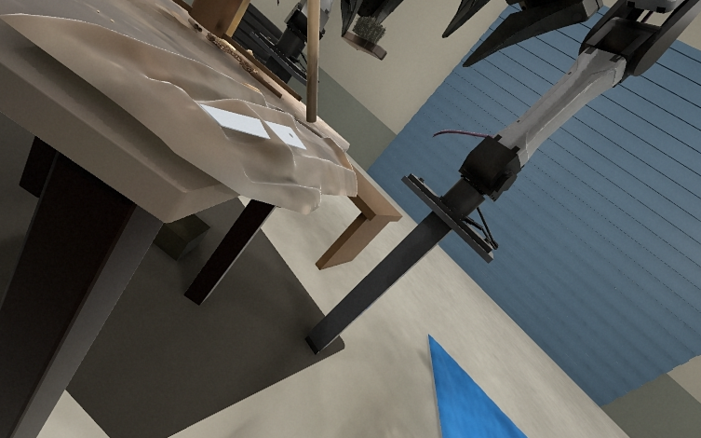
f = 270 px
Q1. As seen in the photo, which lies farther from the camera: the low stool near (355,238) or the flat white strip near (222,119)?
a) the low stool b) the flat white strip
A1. a

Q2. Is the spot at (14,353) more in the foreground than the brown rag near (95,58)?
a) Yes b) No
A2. b

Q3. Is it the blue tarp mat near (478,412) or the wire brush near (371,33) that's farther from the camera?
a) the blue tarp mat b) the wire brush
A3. a

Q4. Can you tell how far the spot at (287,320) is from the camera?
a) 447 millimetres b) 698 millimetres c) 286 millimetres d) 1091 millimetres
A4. b

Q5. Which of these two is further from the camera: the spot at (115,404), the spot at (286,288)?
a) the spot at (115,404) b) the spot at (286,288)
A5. b

